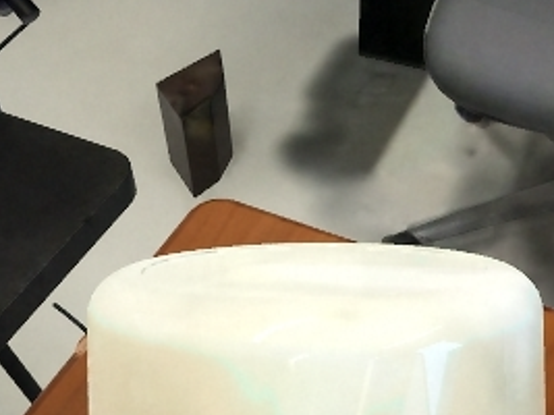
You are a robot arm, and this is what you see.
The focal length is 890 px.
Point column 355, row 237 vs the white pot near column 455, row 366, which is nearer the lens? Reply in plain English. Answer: the white pot near column 455, row 366
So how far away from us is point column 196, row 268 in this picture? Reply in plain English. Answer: Point column 196, row 268 sits about 0.24 m away.
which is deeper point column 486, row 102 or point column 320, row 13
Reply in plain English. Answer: Point column 320, row 13 is the more distant one.
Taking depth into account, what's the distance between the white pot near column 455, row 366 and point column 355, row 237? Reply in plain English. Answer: Roughly 1.23 m.
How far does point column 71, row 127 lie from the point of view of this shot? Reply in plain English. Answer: 1.64 m or so.
